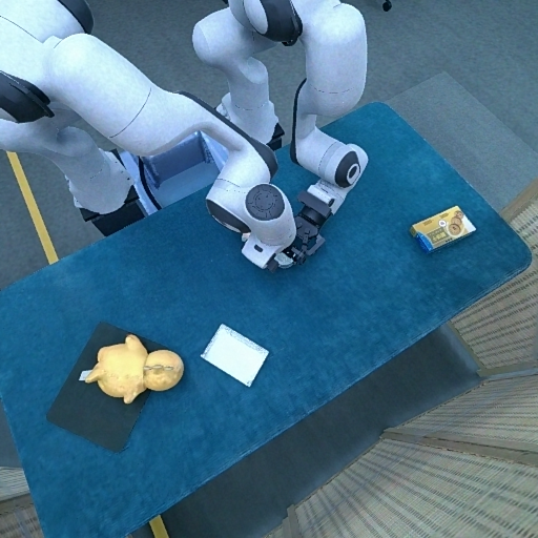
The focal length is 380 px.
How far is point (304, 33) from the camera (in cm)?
62.3
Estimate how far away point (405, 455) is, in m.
1.131
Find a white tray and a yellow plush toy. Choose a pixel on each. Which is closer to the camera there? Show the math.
White tray: pixel (236, 364), depth ≈ 93.9 cm
Yellow plush toy: pixel (128, 366), depth ≈ 85.1 cm
Compare the depths: 85.1 < 93.9
Closer to the camera: yellow plush toy
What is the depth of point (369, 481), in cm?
112.6
